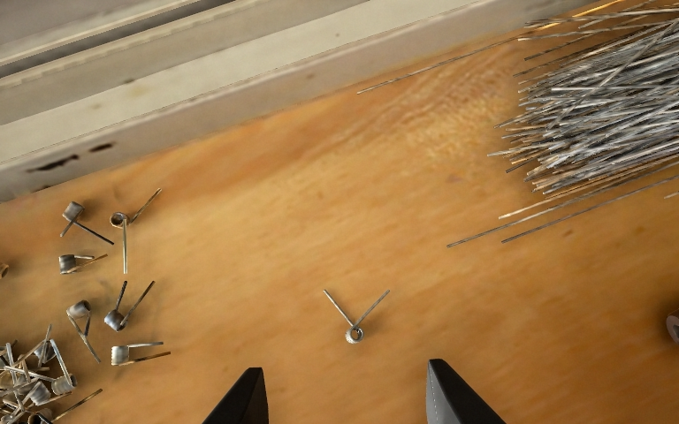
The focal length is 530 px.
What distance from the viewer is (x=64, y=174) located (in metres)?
0.145

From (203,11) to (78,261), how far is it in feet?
0.246

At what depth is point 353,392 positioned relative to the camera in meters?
0.139

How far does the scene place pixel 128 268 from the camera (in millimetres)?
146

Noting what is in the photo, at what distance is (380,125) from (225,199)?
0.049m

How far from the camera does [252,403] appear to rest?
0.307 feet

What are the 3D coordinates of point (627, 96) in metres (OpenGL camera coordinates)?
(0.077, 0.031, -0.142)

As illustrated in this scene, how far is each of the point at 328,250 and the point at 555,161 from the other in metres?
0.065

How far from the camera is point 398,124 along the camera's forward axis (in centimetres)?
15.2

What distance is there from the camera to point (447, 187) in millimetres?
148

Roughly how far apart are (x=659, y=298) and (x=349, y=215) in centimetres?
8.6

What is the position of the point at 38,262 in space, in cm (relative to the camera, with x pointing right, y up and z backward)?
(-8.3, -1.4, -14.6)

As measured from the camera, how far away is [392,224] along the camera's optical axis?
147 mm

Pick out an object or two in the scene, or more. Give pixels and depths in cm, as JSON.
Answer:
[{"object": "coiled metal wire", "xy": [360, 331], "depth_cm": 13.8}, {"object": "spring", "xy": [76, 209], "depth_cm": 14.5}]

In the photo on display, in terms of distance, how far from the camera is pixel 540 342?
0.460ft
